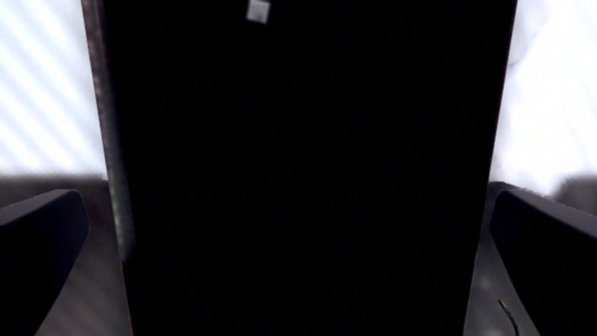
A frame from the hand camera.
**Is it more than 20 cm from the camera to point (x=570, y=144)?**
no

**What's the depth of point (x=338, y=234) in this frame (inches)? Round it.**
It's 3 in away.

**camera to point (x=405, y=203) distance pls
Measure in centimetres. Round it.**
Maybe 7 cm.

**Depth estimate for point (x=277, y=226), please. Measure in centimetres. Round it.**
The depth is 7 cm.

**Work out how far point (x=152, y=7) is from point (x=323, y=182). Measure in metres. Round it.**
0.04 m

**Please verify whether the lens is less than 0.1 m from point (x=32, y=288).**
yes

